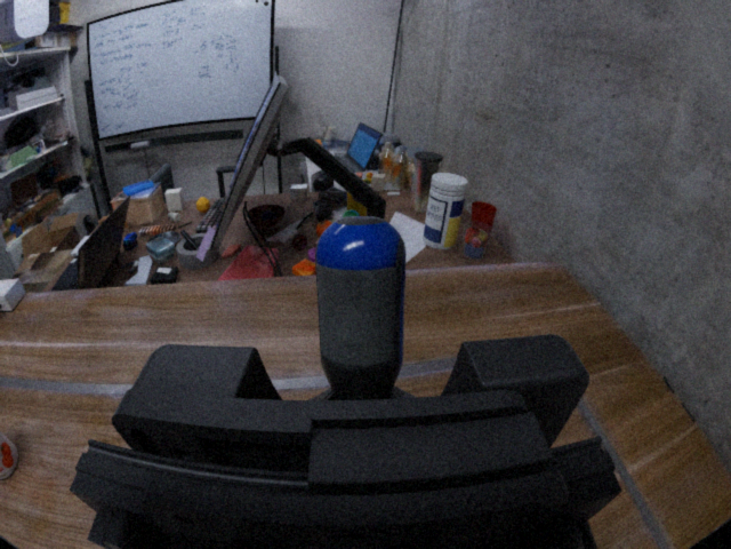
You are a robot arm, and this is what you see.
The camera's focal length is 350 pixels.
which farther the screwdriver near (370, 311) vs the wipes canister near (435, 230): the wipes canister
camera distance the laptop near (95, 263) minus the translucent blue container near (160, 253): -164 millimeters
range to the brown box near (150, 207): 1067 millimeters
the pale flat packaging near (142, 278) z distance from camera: 809 millimeters
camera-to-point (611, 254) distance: 609 millimeters
